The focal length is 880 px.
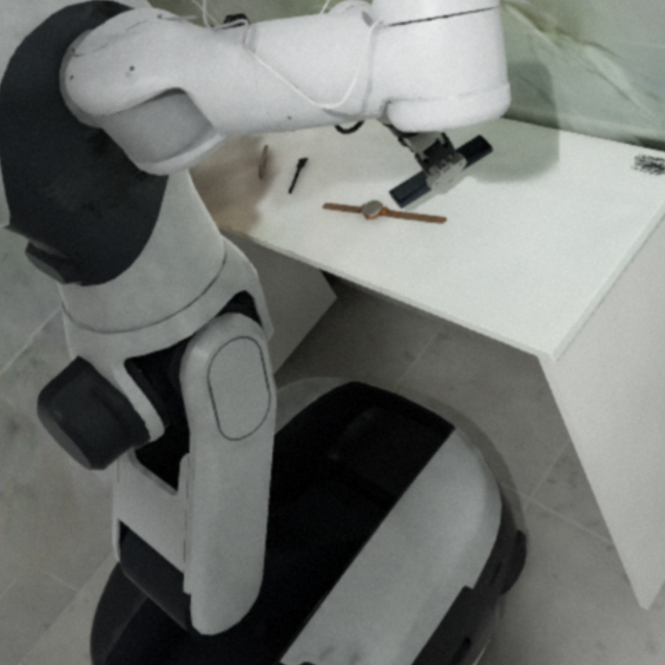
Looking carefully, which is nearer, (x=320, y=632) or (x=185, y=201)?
(x=185, y=201)

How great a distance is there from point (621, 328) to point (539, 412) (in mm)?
789

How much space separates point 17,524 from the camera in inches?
78.35

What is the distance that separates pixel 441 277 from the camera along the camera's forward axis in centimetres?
113.4

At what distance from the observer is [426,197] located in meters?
1.243

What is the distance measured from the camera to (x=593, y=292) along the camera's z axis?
1018mm

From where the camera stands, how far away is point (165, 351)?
1.171 m

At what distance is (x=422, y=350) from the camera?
7.032 feet

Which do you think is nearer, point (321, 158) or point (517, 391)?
point (321, 158)

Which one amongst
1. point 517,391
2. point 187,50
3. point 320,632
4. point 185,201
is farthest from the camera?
point 517,391

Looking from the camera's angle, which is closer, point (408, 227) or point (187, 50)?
point (187, 50)

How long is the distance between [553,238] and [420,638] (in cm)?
67.0

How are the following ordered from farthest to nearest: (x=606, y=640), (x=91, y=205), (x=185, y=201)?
(x=606, y=640)
(x=185, y=201)
(x=91, y=205)

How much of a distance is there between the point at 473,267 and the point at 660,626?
0.837m

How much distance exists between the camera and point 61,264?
1.062m

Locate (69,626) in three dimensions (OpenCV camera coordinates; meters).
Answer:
(-0.594, 0.668, 2.121)

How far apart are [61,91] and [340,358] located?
1.452 meters

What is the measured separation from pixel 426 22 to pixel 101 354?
0.673 metres

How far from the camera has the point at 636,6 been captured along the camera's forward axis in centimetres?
95.7

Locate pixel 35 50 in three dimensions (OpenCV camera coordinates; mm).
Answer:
(-273, -260, 824)

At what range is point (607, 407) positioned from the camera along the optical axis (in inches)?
46.50

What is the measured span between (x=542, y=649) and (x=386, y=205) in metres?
0.890

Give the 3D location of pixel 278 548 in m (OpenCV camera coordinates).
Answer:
(-0.088, 0.360, 1.519)
